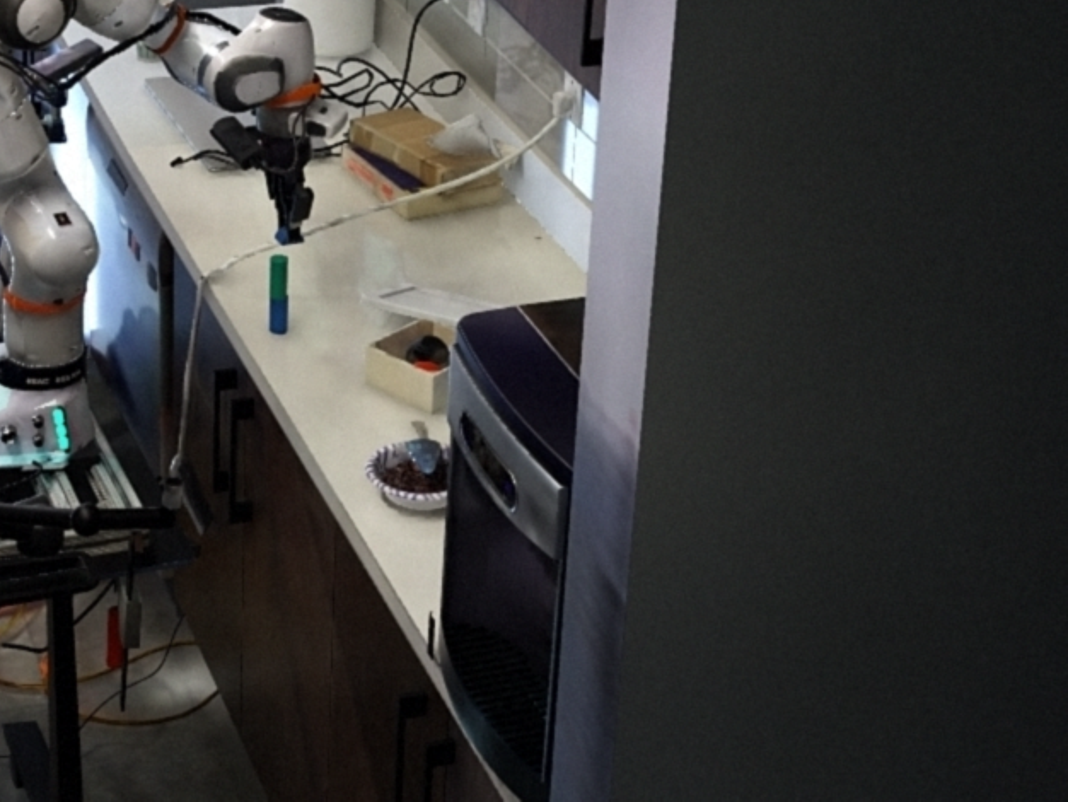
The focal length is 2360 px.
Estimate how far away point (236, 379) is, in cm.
365.2
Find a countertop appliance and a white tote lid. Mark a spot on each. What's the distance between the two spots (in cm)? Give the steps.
Countertop appliance: at (502, 712), depth: about 264.0 cm
White tote lid: at (391, 301), depth: about 352.1 cm
Gap in the image plane: about 42.3 cm
Depth gap = 352.1 - 264.0 = 88.1 cm
Total distance = sqrt(gap in the image plane^2 + depth gap^2) = sqrt(42.3^2 + 88.1^2) = 97.7 cm
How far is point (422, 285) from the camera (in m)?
3.736
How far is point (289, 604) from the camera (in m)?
3.488
